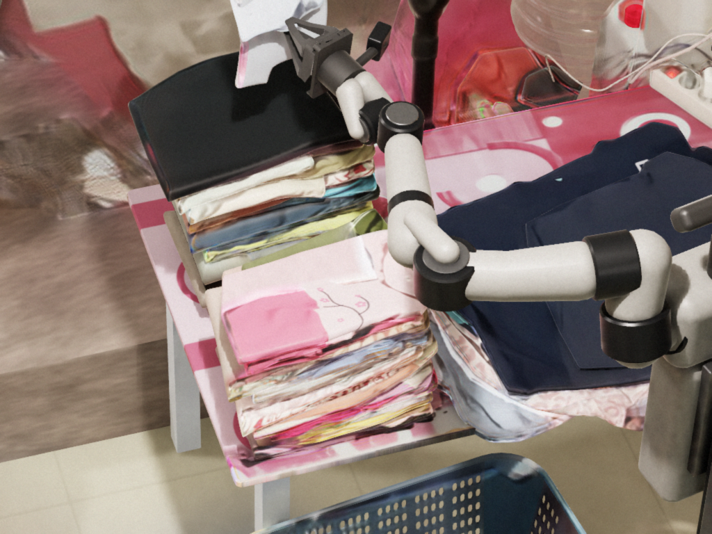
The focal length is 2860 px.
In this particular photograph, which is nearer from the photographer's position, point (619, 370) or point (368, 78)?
point (368, 78)

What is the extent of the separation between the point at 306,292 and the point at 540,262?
0.54 meters

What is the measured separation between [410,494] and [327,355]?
0.28 m

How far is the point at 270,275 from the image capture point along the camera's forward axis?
4.25 metres

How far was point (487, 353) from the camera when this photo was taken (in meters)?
4.42

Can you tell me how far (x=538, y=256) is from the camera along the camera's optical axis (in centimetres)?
380.7

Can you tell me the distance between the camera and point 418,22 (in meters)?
5.03

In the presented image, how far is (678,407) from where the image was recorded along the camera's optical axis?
4.01 metres

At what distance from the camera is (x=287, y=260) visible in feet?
14.03

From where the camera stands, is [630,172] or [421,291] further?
[630,172]

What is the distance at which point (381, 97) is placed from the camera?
4.07m

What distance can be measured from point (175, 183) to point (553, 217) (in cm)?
66.5

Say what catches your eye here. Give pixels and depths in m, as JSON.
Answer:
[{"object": "folded cream garment", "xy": [249, 198], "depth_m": 4.353}, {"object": "blue laundry basket", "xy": [519, 484], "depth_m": 4.402}, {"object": "folded pink shirt", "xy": [371, 272], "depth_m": 4.257}, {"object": "folded pink garment", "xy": [256, 368], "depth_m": 4.179}]

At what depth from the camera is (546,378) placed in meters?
4.41

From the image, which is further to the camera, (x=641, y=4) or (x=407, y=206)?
(x=641, y=4)

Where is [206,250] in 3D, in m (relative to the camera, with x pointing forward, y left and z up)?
(4.408, 0.230, 0.025)

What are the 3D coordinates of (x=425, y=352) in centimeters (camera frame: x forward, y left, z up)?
(429.7, -10.5, -12.9)

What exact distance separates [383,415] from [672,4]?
1027 mm
